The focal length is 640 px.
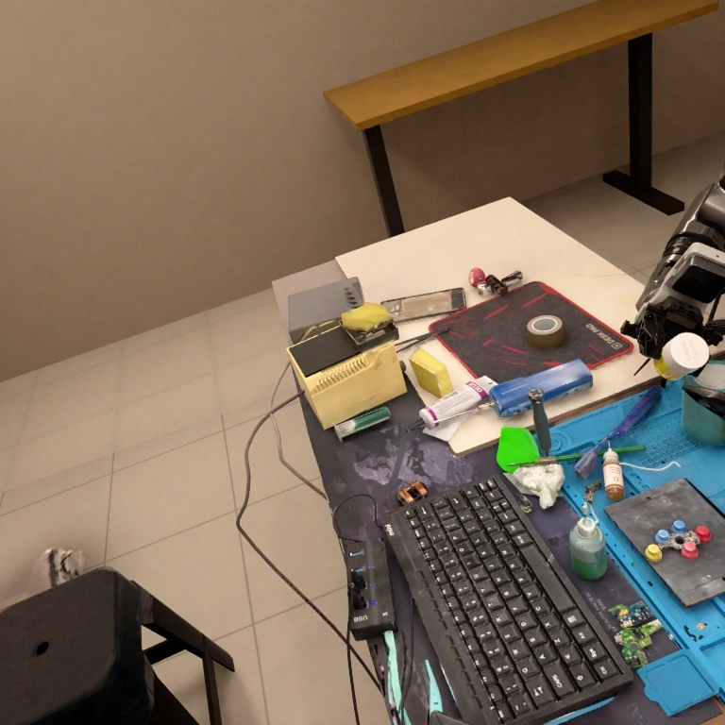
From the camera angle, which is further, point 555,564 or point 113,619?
point 113,619

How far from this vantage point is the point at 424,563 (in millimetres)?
673

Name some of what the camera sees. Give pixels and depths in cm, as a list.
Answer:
- soldering station [330,364]: 88.5 cm
- black keyboard [468,537]: 69.3 cm
- small flux bottle [612,489]: 68.6 cm
- green dropper bottle [592,556]: 60.6 cm

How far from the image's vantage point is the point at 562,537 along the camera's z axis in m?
0.677

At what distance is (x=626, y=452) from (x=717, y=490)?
98 millimetres

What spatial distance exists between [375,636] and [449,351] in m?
0.459

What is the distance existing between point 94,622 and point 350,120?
5.586 ft

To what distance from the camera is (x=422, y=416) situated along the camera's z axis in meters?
0.839

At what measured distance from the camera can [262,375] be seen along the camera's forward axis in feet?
8.012

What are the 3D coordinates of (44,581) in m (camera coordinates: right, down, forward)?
(-0.920, 0.633, 1.863)

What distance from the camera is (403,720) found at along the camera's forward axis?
21.89 inches

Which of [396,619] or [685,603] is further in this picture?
[396,619]

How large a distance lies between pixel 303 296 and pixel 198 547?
1029 millimetres

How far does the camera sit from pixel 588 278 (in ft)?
3.431

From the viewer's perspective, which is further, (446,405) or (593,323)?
(593,323)

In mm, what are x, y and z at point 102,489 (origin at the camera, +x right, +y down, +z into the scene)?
(-863, 421, 2134)

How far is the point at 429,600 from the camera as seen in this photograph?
25.01 inches

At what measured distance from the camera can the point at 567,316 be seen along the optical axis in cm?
96.9
